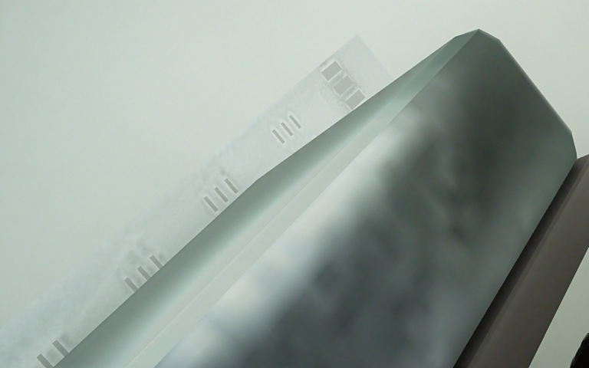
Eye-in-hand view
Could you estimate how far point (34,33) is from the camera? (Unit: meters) 0.243 m
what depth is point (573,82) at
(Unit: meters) 0.419 m
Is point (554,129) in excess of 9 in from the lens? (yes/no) no
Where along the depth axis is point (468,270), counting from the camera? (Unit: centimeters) 13.4 cm
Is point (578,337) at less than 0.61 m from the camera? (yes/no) yes
